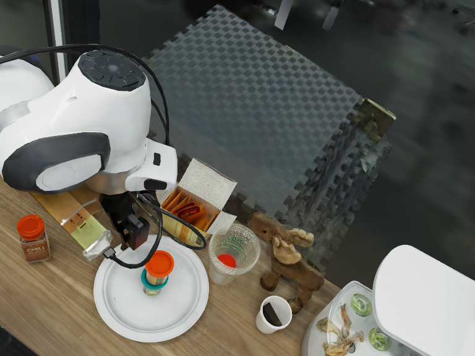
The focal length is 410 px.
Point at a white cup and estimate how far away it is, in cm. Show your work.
Pixel: (282, 308)
Opposite edges: (267, 333), (281, 297)
Size in the image = √((281 - 267)² + (333 - 297)²) = 39 px
True size ≈ 8.0 cm
Depth = focal length · true size / size in the image = 410 · 8.0 / 39 = 84.1 cm
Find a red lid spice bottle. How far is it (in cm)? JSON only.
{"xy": [34, 254], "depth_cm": 77.0}
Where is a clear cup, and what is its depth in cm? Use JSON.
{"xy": [220, 274], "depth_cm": 79.9}
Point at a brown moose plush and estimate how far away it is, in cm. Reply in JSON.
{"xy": [297, 266], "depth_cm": 79.9}
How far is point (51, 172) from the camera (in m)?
0.42
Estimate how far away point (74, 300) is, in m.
0.77
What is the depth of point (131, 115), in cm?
44.5
